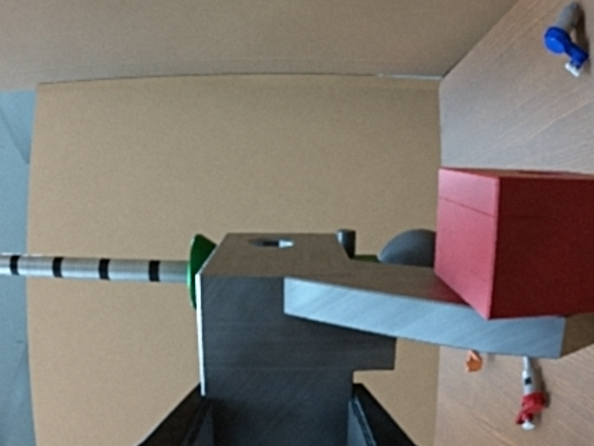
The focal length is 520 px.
- Find the distance between pixel x=257, y=306 and the camera. In cm, please. No need to be exact.
= 8
- Measure how far the clamp at pixel x=268, y=373 and the red silver fitting at pixel x=524, y=417 are from each other. In cm, please. No need to be exact.
= 52
- Can you measure the blue fitting at pixel x=556, y=40 to pixel x=257, y=306 (cm)? No need to be exact.
= 43
- Check which of the blue fitting at pixel x=556, y=40 and the red silver fitting at pixel x=524, y=417 is farther from the camera.
= red silver fitting
